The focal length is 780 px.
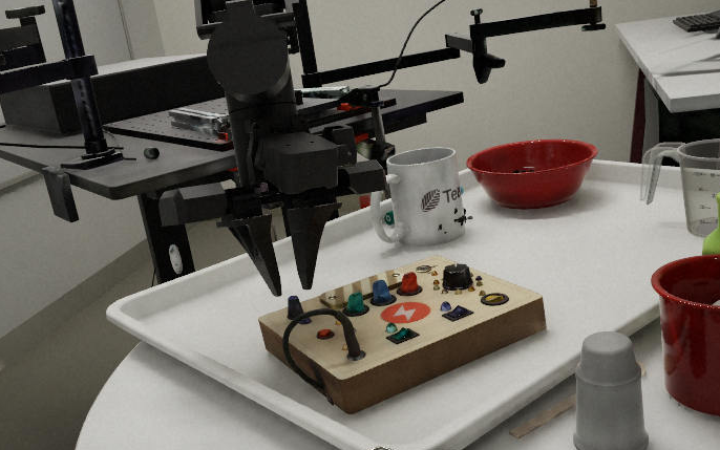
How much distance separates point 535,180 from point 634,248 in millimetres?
169

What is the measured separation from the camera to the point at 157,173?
968mm

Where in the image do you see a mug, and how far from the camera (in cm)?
[415,218], 88.3 cm

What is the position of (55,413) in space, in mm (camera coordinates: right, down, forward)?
(-871, 540, 2212)

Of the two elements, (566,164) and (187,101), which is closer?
(566,164)

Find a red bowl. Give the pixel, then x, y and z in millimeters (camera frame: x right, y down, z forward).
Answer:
[493,164], at (181, -82, 1056)

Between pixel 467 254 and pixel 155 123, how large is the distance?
705 millimetres

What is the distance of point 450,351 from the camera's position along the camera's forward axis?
1.957 feet

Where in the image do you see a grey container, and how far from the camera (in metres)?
(601,428), 0.472 metres

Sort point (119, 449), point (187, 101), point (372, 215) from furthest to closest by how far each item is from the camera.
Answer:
1. point (187, 101)
2. point (372, 215)
3. point (119, 449)

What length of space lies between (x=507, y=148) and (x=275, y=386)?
1.866ft

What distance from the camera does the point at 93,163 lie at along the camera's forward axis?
1069mm

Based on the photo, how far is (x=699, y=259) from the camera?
21.66 inches

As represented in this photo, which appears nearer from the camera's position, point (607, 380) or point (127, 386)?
point (607, 380)

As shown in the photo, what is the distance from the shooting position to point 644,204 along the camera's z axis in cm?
92.3

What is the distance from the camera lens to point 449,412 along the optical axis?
0.546 m

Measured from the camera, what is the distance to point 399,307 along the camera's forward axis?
654mm

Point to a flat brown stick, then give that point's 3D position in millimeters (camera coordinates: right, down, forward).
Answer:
[549,414], at (129, 129, 530)

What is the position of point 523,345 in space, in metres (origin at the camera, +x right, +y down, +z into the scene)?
(0.131, 0.097, 0.626)

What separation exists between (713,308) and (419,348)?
20.4 centimetres

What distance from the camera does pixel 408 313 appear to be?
0.641 m
